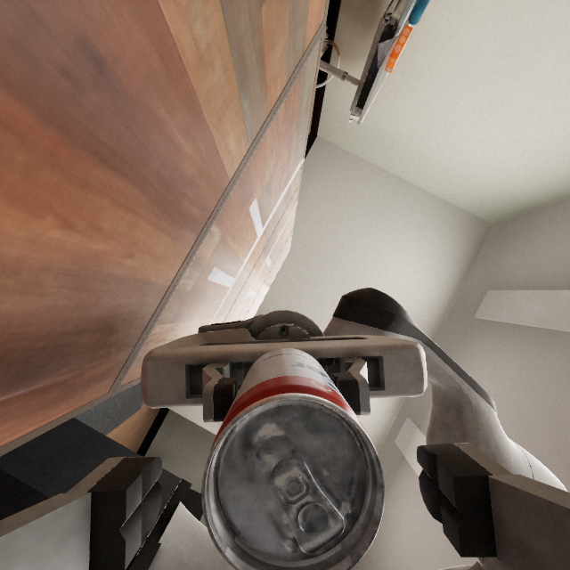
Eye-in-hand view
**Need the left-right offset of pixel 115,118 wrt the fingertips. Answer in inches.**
left by 4.0 inches

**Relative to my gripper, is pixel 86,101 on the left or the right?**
left

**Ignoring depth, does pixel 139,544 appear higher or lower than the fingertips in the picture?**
lower

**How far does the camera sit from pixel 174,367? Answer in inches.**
6.6 inches

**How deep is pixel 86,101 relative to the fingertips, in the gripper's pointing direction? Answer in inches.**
1.5 inches

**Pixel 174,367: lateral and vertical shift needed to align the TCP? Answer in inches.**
left by 3.0 inches, up by 0.5 inches

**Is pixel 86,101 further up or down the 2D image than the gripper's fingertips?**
up

